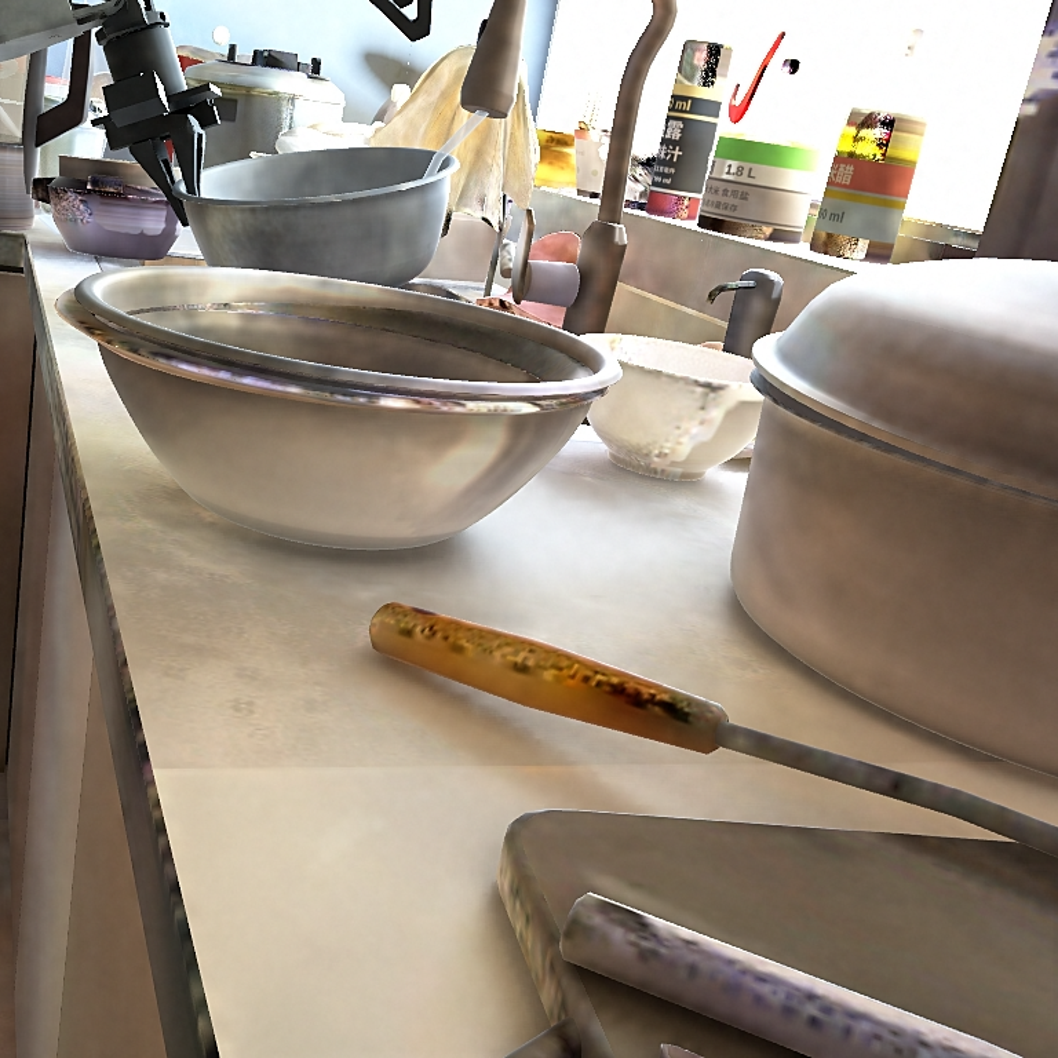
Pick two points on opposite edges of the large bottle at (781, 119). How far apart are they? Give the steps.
Actual span ≈ 9.7 cm
Edges: (726, 106), (826, 130)
Span in pixels = √((826 - 726)² + (130 - 106)²) = 103 px
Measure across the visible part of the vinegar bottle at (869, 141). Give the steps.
Actual span ≈ 7.1 cm
Edges: (840, 133), (919, 155)
Span in pixels = √((919 - 840)² + (155 - 133)²) = 82 px
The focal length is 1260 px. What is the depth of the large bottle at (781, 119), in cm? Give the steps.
Depth = focal length · actual span / span in pixels = 1260 · 9.7 / 103 = 118.7 cm
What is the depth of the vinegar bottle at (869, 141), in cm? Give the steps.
Depth = focal length · actual span / span in pixels = 1260 · 7.1 / 82 = 109.1 cm
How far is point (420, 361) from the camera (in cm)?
71.1
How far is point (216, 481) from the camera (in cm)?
54.4
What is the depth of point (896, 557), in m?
0.471
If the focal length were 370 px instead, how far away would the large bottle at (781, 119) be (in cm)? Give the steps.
Depth = focal length · actual span / span in pixels = 370 · 9.7 / 103 = 34.8 cm
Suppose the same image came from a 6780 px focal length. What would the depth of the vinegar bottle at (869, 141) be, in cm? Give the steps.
Depth = focal length · actual span / span in pixels = 6780 · 7.1 / 82 = 587.0 cm
